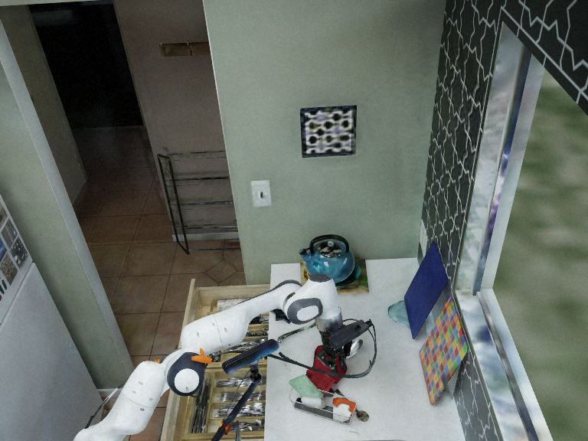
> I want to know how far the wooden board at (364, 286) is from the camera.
230 cm
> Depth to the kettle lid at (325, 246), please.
227 cm
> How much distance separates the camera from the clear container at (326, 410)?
180 cm
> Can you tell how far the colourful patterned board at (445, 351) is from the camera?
182 cm
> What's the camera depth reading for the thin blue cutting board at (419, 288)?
210 cm
